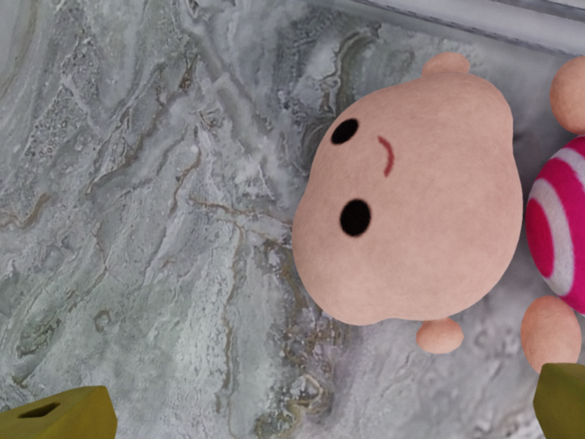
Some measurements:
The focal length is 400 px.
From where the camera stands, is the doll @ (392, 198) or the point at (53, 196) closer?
The doll @ (392, 198)
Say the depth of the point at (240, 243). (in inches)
Approximately 9.4 inches
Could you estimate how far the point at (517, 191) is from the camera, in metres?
Approximately 0.141 metres
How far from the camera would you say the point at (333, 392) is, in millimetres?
Approximately 217 millimetres
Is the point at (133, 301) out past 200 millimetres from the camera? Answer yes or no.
Yes
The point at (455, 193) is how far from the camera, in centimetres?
Approximately 12.7 centimetres
